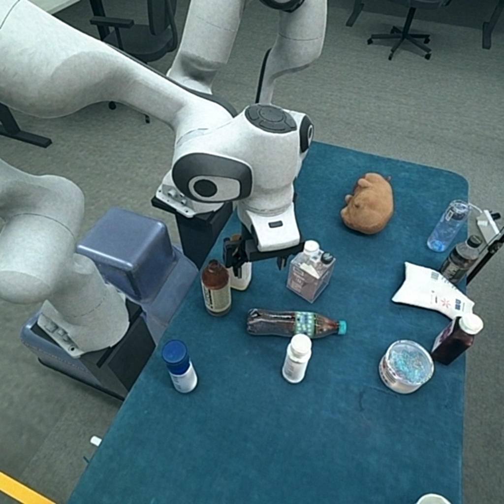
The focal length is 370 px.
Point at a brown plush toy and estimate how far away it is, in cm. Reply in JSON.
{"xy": [368, 195], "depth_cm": 102.0}
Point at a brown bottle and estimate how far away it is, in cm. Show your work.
Location: (214, 301)
Edges: (202, 288), (229, 286)
Size in pixels = √((229 - 202)² + (288 - 286)²) = 27 px
True size ≈ 6.3 cm
Distance = focal length · true size / size in pixels = 370 · 6.3 / 27 = 86.3 cm
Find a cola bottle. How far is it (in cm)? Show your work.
Location: (278, 319)
Edges: (247, 320), (338, 327)
Size in pixels = √((338 - 247)² + (327 - 320)²) = 91 px
True size ≈ 22.0 cm
Distance = focal length · true size / size in pixels = 370 · 22.0 / 91 = 89.5 cm
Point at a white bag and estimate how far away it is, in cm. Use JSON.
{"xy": [446, 300], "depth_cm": 93.3}
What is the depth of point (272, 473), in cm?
72.6
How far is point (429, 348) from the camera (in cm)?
89.3
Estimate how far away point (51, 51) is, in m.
0.376
